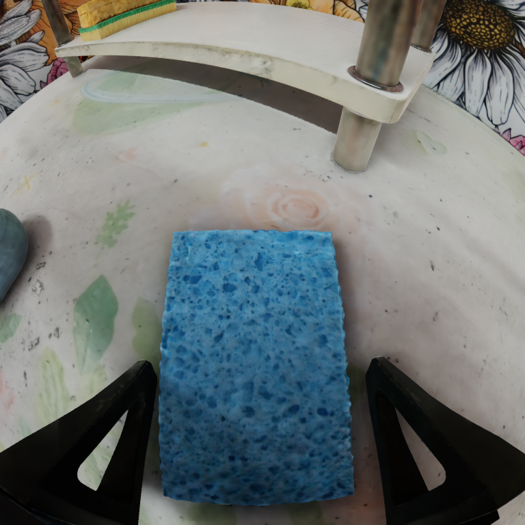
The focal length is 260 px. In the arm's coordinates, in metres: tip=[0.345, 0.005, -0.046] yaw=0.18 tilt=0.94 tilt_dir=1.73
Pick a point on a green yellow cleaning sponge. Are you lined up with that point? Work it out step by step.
Green yellow cleaning sponge: at (139, 14)
Where the gripper would land if lowered vertically: (261, 376)
Gap right in the picture ≈ -0.145 m
Gap up in the picture ≈ 0.349 m
Picture right, in the arm's axes = (cos(yaw), sin(yaw)) = (cos(0.18), sin(0.18)) = (0.984, 0.179)
Picture up, in the arm's axes = (-sin(yaw), cos(yaw)) = (-0.179, 0.984)
Move = gap right × picture right + gap up × picture up = -0.145 × (0.984, 0.179) + 0.349 × (-0.179, 0.984) = (-0.205, 0.317) m
Target = tip + move = (0.345, 0.005) + (-0.205, 0.317) = (0.140, 0.322) m
Length of the move = √((-0.205)² + 0.317²) = 0.378 m
Lined up (within 0.02 m)? 0.378 ≥ 0.02, so no
